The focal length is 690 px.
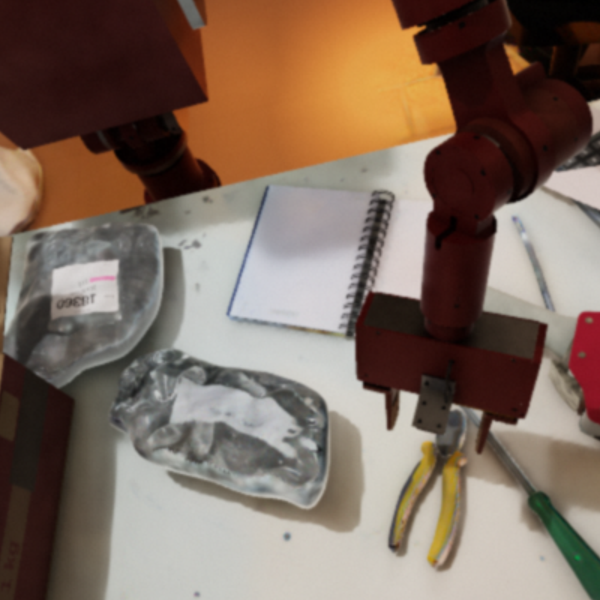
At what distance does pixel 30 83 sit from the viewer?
81.8 cm

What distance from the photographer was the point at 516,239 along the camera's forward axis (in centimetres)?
84.2

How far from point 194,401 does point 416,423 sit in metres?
0.248

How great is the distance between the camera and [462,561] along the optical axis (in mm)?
698

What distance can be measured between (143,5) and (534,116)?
46.1 centimetres

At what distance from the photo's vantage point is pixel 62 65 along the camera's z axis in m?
0.798

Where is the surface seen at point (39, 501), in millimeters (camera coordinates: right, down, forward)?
(-298, 231, 748)

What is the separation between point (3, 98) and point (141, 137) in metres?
0.234

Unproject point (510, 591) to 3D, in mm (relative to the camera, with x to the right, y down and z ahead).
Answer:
(196, 278, 679)

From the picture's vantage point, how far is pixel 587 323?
2.361 ft

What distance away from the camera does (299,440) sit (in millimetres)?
696

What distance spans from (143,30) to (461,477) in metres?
0.598

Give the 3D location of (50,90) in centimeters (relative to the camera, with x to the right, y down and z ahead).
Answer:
(-31.6, -26.5, 83.9)

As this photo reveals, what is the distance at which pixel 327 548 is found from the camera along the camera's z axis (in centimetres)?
72.4

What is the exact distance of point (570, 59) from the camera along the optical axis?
1809 millimetres

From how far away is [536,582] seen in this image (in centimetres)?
67.9
